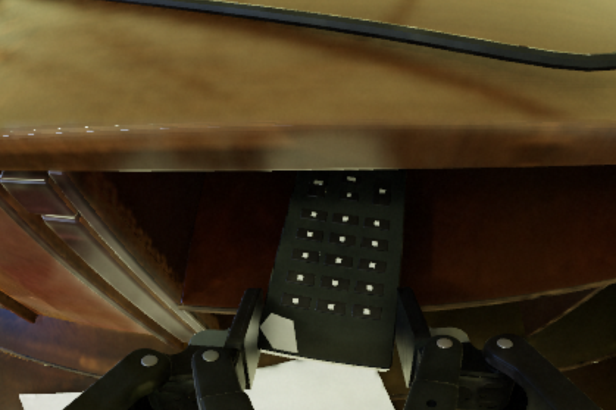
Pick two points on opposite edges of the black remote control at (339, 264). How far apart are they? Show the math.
Physical size ≈ 5.1 cm
Opposite edges: (274, 258), (401, 271)
Size in pixels = √((401 − 274)² + (271 − 258)²) = 128 px
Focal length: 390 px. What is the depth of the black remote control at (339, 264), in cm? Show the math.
Depth = focal length × physical size / size in pixels = 390 × 5.1 / 128 = 15.5 cm
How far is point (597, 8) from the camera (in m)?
0.115
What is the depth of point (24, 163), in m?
0.082
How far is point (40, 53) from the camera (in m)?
0.095
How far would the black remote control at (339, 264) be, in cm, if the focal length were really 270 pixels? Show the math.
Depth = focal length × physical size / size in pixels = 270 × 5.1 / 128 = 10.8 cm
